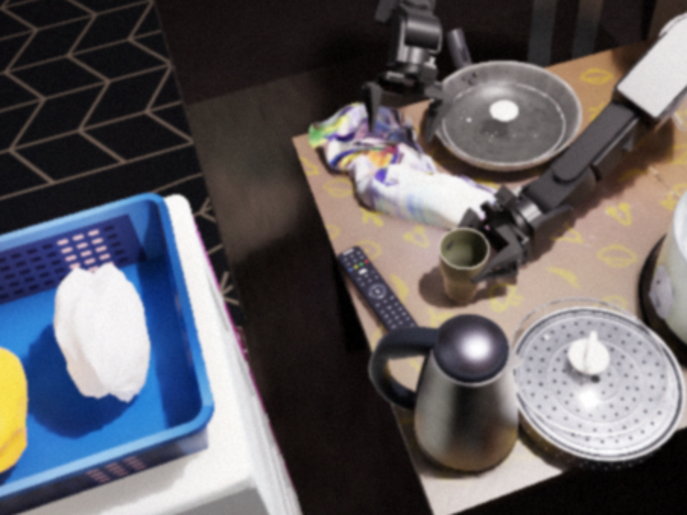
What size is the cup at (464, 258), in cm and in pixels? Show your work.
Physical size ≈ 12.1 cm
Edge pixels: (464, 227), (464, 300)
Size in pixels = 300 - 227 = 73 px
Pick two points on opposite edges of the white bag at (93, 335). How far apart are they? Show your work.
Physical size ≈ 8.2 cm
Edge pixels: (57, 342), (145, 327)
Size in pixels = √((145 - 57)² + (342 - 327)²) = 89 px
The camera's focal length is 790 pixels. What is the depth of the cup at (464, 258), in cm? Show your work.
Depth = focal length · physical size / size in pixels = 790 · 12.1 / 73 = 130.9 cm
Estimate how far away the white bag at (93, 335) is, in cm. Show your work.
Depth = focal length · physical size / size in pixels = 790 · 8.2 / 89 = 72.8 cm
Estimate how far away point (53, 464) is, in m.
0.761
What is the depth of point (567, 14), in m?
2.893
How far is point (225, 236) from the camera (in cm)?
235.1
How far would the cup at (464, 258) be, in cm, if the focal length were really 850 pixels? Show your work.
Depth = focal length · physical size / size in pixels = 850 · 12.1 / 73 = 140.9 cm
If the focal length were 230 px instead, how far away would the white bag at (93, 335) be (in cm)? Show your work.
Depth = focal length · physical size / size in pixels = 230 · 8.2 / 89 = 21.2 cm
